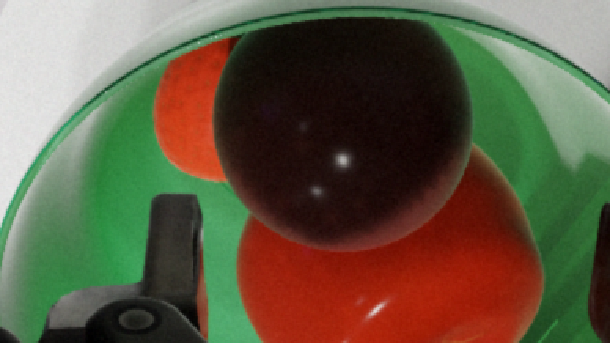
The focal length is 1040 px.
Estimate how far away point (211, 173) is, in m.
0.262
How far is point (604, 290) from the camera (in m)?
0.160
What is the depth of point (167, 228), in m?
0.148
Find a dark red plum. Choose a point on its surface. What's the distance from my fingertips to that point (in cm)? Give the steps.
Where the fingertips would meet: at (389, 234), depth ≈ 17.1 cm
Dark red plum: at (315, 121), depth ≈ 19.6 cm
Ahead = object depth - fingertip depth = 19.6 - 17.1 = 2.5 cm
Right of the fingertips ≈ -0.9 cm
Down from the fingertips ≈ -1.8 cm
Total distance = sqrt(ahead^2 + right^2 + down^2) = sqrt(2.5^2 + (-0.9)^2 + (-1.8)^2) = 3.2 cm
